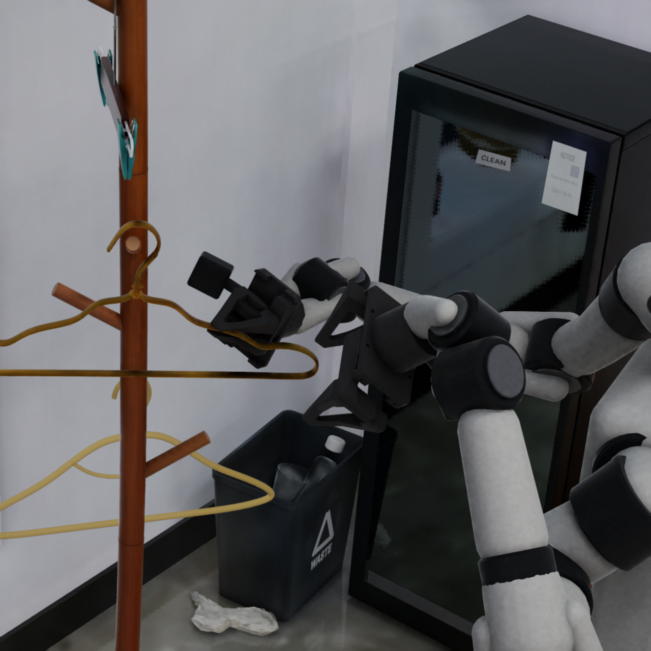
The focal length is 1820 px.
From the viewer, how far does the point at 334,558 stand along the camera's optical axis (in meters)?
3.397

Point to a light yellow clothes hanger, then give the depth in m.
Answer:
(268, 489), 2.383 m

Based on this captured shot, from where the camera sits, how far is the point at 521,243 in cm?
283.9

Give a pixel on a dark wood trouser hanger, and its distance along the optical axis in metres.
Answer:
(126, 133), 1.907 metres

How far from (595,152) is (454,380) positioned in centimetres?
124.0

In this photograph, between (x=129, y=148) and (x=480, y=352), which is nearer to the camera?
(x=480, y=352)

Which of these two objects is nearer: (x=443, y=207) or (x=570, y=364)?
(x=570, y=364)

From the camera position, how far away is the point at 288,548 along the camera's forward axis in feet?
10.495

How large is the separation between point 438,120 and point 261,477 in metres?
0.855

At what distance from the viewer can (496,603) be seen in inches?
59.23

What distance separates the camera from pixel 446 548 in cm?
317.3

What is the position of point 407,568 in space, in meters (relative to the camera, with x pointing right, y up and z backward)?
(0.145, -0.433, -3.250)

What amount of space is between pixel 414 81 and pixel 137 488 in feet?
3.001

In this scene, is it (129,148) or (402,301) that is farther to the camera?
(402,301)

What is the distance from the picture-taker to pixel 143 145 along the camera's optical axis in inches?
79.46

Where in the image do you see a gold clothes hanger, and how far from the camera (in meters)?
[151, 258], 1.984 meters

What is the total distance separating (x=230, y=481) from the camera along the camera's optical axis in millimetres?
3190

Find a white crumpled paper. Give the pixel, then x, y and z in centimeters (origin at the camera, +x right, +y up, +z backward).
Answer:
(214, 618), at (-19.9, -52.3, -325.8)

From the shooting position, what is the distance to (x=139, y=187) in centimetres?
204.2

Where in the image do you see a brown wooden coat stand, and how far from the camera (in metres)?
(126,565), 2.314 metres

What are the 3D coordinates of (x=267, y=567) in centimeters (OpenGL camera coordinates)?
(-10.3, -43.2, -324.7)

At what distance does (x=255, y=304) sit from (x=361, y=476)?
47.21 inches
